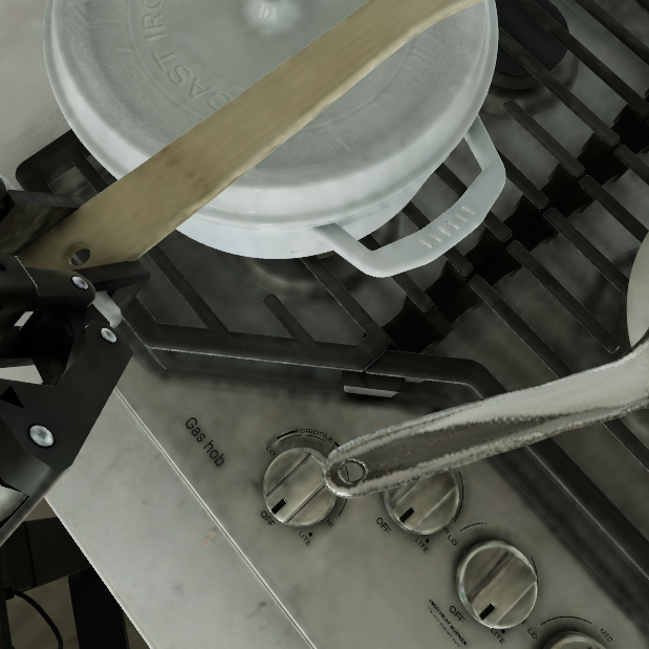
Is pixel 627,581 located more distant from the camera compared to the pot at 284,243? Yes.
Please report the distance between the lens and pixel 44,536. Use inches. Depth: 42.2 in.
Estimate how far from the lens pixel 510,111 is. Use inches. 19.6 in.
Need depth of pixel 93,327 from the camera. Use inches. The camera is 7.8 in from pixel 93,327.
